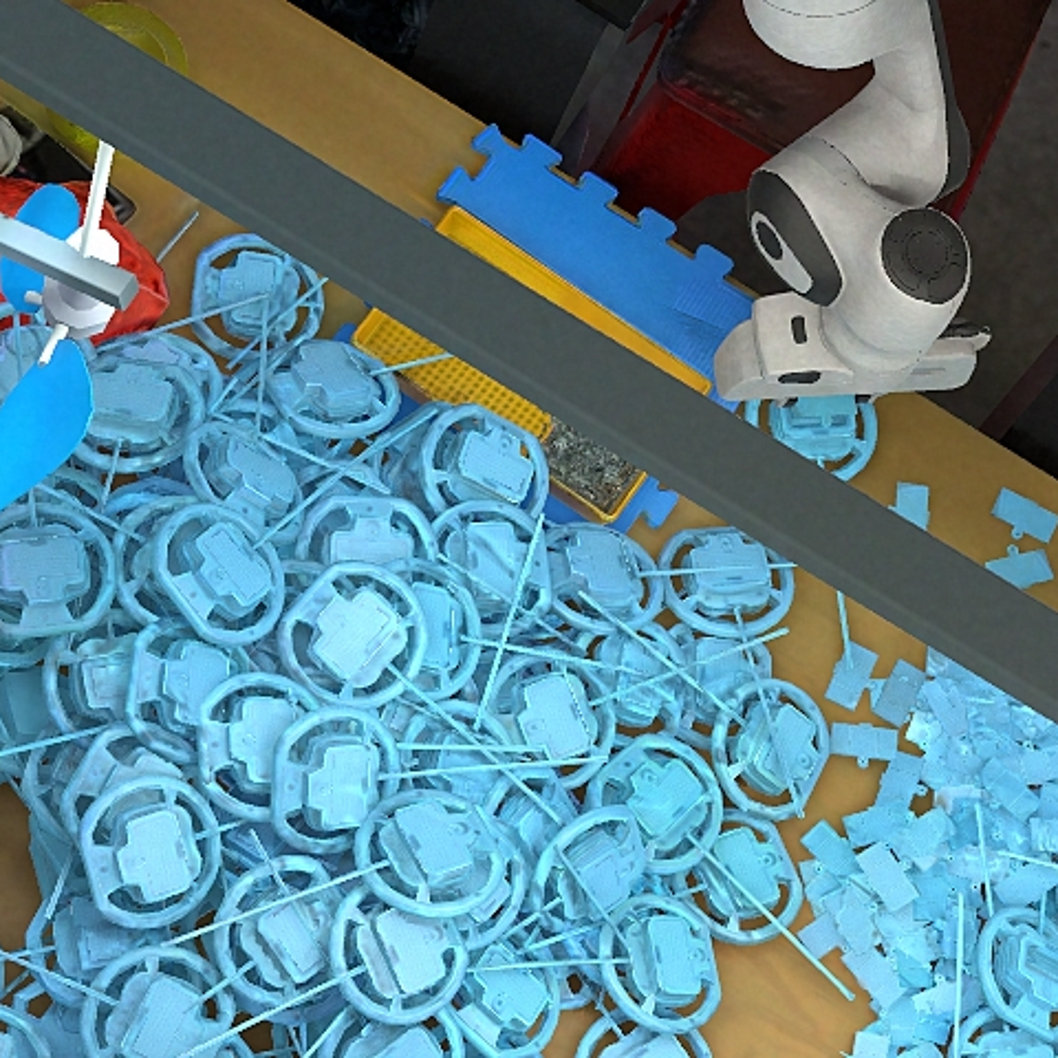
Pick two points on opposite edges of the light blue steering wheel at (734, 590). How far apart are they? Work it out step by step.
Physical size: about 10.9 cm
Edge pixels: (663, 547), (781, 619)
Apparent size = sqrt((781 - 663)^2 + (619 - 547)^2) = 138 px
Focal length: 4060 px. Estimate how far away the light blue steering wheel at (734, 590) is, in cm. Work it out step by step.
Depth = focal length * physical size / apparent size = 4060 * 10.9 / 138 = 320.7 cm
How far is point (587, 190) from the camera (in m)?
3.254
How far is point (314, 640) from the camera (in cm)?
291.9
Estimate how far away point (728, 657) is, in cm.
313.1
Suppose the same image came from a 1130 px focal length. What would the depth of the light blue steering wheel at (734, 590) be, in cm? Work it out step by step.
Depth = focal length * physical size / apparent size = 1130 * 10.9 / 138 = 89.3 cm
